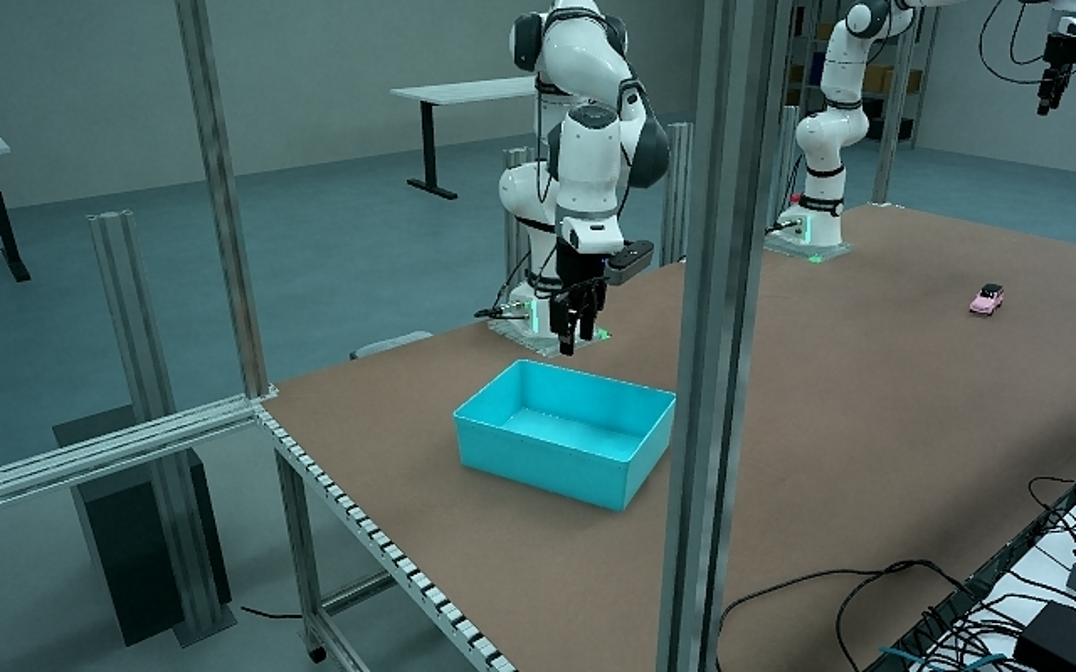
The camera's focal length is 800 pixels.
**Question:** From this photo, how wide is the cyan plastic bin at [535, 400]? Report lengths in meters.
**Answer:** About 0.36 meters.

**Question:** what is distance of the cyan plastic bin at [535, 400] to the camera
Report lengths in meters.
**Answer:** About 1.57 meters.

